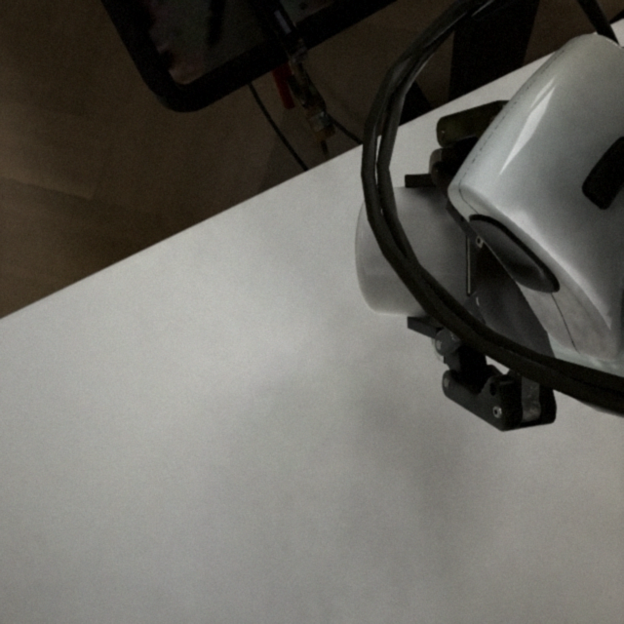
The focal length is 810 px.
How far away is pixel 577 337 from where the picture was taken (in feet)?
0.792

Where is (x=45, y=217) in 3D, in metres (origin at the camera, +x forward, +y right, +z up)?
(1.403, -0.463, 0.163)

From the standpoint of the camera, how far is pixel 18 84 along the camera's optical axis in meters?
1.462

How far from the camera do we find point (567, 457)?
0.521 meters

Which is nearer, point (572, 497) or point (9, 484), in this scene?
point (572, 497)

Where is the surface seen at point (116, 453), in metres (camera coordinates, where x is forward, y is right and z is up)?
(0.560, -0.135, -0.098)

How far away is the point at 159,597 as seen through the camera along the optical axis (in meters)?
0.538

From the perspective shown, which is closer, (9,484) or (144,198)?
(9,484)

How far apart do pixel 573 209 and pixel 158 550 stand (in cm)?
40.9

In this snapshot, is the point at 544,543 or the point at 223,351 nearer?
the point at 544,543

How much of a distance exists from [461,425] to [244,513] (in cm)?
15.6

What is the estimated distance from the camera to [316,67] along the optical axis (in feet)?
4.577

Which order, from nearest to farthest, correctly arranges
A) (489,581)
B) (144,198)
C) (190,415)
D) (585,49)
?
(585,49), (489,581), (190,415), (144,198)

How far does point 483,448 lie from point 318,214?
19.6cm

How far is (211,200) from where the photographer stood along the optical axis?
1371mm

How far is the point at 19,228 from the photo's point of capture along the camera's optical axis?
1405mm

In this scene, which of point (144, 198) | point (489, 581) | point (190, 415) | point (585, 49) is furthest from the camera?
point (144, 198)

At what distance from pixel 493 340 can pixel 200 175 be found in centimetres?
124.0

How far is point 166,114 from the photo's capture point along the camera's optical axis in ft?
4.637

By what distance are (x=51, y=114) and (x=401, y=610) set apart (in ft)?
3.915

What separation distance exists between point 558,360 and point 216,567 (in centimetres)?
41.3

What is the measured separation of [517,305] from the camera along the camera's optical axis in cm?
29.0

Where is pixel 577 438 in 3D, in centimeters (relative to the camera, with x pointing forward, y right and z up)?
(52.3, 17.2, -8.2)
